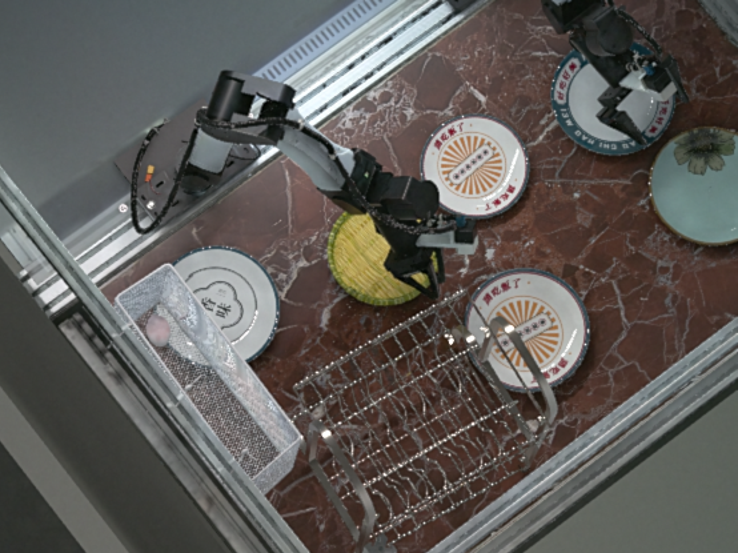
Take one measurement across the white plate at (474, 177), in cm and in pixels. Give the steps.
Actual size ≈ 17.7 cm
Edges: (446, 121), (505, 210)
Apparent size = √((505 − 446)² + (210 − 121)²) = 107 px
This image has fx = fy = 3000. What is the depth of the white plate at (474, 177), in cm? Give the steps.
Depth = focal length × actual size ÷ apparent size = 3000 × 17.7 ÷ 107 = 496.3 cm
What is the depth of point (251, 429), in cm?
457.6
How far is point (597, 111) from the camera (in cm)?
488.2
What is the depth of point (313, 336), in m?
4.807
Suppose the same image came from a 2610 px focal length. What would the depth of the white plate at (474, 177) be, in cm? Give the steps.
Depth = focal length × actual size ÷ apparent size = 2610 × 17.7 ÷ 107 = 431.7 cm
